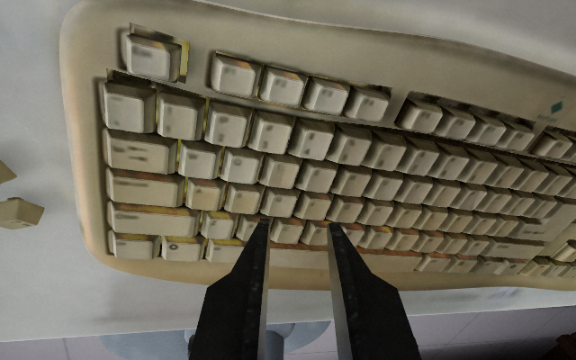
Of the point at (535,250) and the point at (207,298), the one sitting further away is the point at (535,250).
Of the point at (520,255) and the point at (214,355), the one sitting further away is the point at (520,255).
Of the point at (335,357) and the point at (386,216), the one sitting further away is the point at (335,357).
Relative to the camera, the point at (31,344) sits at a depth of 105 cm.
The vector from the point at (535,250) to the point at (31,344) has a length of 143 cm.
